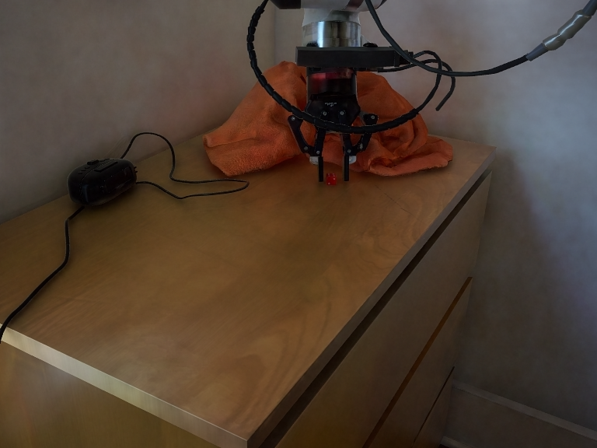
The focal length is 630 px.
How far does the black cord at pixel x=48, y=278 sit from pixel x=237, y=77 in centimeters? No need to be exact. Number only.
68
What's the as-the-crow-flies distance from pixel x=441, y=347 to pixel x=368, y=127 in centimeters? No need to be exact. Number only.
53
Compute the depth of the black cord at pixel x=48, y=278 in camera coordinates. Measure in centimeters. No need to be exact. Number only.
69
distance camera pixel x=441, y=347
Measure in centimeters. No need to be exact. Number only.
114
Please tell me the depth of pixel x=340, y=13 as seen from the camera. Measure in centimeters. No need to be exact. Number only.
89
Does the camera see pixel x=558, y=384 from a shorter distance than pixel x=567, y=166?
No
Can you estimate how far pixel x=498, y=309 is from pixel x=340, y=13 in centimeters? No need to be exact. Number only.
74
